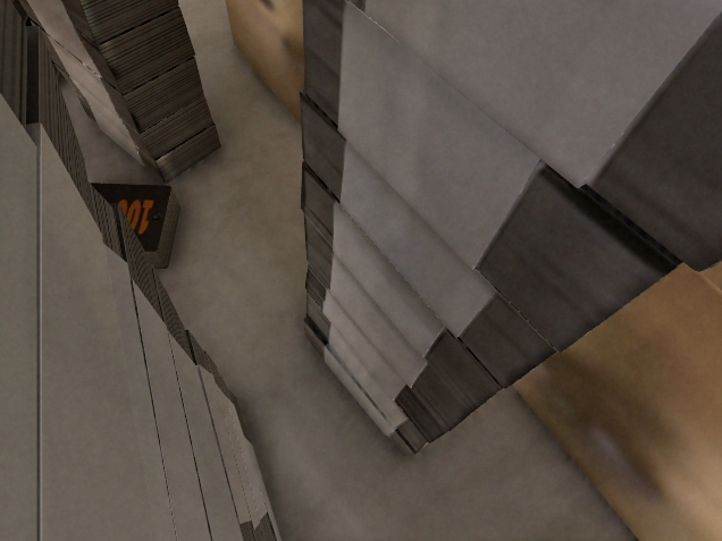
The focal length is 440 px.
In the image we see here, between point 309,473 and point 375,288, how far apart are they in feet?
0.44

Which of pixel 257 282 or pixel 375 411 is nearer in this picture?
pixel 375 411

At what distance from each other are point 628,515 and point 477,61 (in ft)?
0.83

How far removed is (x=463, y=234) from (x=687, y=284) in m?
0.10

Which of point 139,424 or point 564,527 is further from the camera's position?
point 564,527

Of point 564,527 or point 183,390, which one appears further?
point 564,527

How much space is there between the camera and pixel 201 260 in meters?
0.28

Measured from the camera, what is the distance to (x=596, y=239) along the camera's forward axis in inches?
2.68

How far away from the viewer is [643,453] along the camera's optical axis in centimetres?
19.5

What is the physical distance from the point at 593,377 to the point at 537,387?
0.04 m

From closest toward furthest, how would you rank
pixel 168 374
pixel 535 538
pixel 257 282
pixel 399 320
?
pixel 168 374
pixel 399 320
pixel 535 538
pixel 257 282

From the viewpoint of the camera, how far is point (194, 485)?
0.09m

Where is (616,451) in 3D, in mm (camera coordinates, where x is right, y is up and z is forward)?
(122, -87, 209)

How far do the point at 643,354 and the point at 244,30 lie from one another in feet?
1.15

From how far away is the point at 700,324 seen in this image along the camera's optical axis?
142 mm

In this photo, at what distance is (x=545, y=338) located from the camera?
0.292ft

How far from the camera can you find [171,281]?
0.27 metres

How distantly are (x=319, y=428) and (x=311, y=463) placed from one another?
18 mm

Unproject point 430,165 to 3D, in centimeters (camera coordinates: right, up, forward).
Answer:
(1.4, 2.1, 8.9)

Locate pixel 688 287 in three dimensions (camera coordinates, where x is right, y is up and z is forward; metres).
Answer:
(0.104, -0.005, 0.139)

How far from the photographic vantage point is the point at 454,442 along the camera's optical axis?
0.796 ft

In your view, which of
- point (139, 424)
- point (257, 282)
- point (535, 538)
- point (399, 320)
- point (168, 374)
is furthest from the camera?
point (257, 282)

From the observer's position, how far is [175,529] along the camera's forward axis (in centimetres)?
6.8
